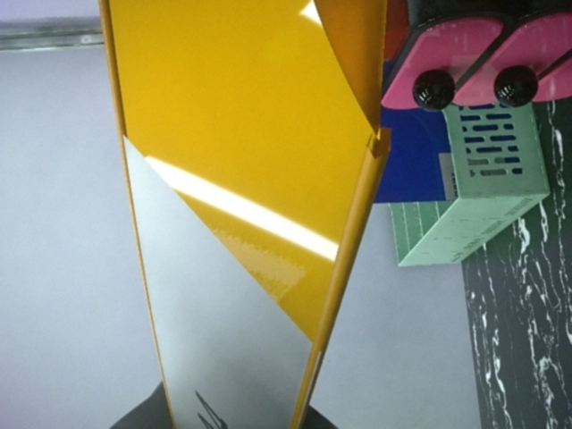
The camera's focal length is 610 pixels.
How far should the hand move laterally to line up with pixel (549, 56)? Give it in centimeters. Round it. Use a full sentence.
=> The side offset from the fingertips to pixel (549, 56) works out to 21 centimeters right.
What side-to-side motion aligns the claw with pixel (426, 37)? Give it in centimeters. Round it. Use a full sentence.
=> I need to move sideways to line up with pixel (426, 37), and the move is 11 centimeters right.
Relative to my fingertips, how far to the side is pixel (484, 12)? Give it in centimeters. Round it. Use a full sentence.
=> The lateral move that lines the hand up with pixel (484, 12) is 14 centimeters right.
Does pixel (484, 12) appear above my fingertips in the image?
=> Yes.
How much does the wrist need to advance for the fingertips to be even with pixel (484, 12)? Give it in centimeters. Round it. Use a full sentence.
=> The axial distance from the jaws to pixel (484, 12) is 24 centimeters.
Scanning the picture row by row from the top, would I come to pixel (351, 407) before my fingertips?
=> No.
